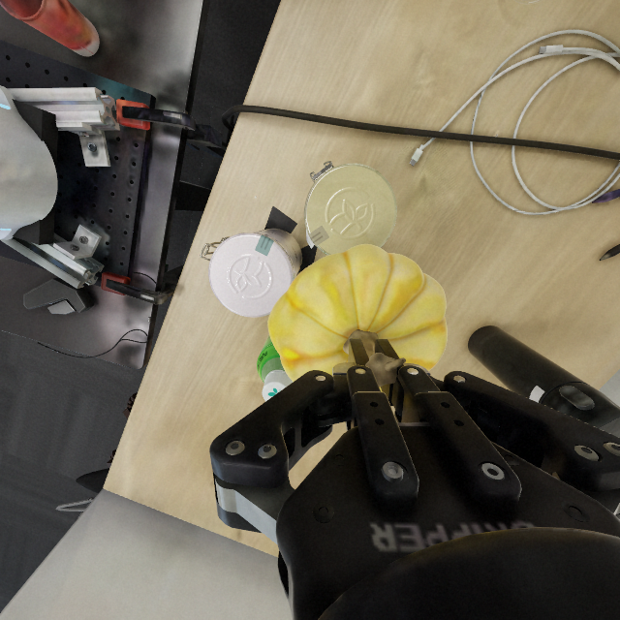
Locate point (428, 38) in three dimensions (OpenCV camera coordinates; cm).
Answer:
(15.3, -35.0, 37.0)

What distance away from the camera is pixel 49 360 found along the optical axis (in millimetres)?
1432

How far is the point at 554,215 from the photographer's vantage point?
429mm

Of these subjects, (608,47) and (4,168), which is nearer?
(4,168)

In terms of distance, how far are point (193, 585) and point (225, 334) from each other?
1.765 ft

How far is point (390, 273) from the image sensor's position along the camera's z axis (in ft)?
0.600

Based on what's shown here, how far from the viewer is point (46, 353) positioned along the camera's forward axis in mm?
1419

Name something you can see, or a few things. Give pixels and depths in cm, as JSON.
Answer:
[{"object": "black power cable", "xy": [439, 134], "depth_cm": 39.2}, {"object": "metal canister", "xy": [363, 197], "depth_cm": 27.7}, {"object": "black tumbler", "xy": [542, 376], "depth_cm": 34.3}, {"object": "pale pink canister", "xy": [245, 264], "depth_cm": 30.2}, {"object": "white charging cable", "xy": [514, 137], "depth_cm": 39.7}]

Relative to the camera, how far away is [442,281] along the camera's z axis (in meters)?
0.467

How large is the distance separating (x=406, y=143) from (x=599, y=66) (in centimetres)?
25.2

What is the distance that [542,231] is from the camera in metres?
0.437

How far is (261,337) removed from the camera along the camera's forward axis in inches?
20.20

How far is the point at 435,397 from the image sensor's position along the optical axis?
10.2 cm

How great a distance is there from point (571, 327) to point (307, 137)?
526 mm

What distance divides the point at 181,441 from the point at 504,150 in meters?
0.758

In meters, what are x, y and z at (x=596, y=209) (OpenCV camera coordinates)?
(0.423, -0.148, 0.424)

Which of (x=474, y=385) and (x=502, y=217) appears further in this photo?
(x=502, y=217)

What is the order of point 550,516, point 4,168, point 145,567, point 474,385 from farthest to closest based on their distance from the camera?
point 145,567 > point 4,168 > point 474,385 > point 550,516
